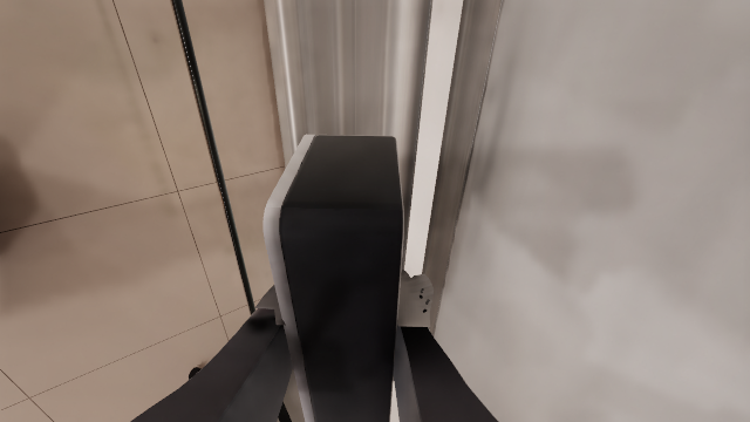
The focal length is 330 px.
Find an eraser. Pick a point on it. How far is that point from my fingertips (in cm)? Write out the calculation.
Where the fingertips would meet: at (348, 291), depth ≈ 10.6 cm
Eraser: at (329, 315), depth ≈ 7.9 cm
Ahead = object depth - fingertip depth = 7.9 - 10.6 = -2.7 cm
Right of the fingertips ≈ -0.2 cm
Down from the fingertips ≈ -0.1 cm
Total distance = √(ahead² + right² + down²) = √((-2.7)² + (-0.2)² + (-0.1)²) = 2.7 cm
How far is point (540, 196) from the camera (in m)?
0.128
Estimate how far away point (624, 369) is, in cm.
11.8
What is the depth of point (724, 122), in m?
0.080
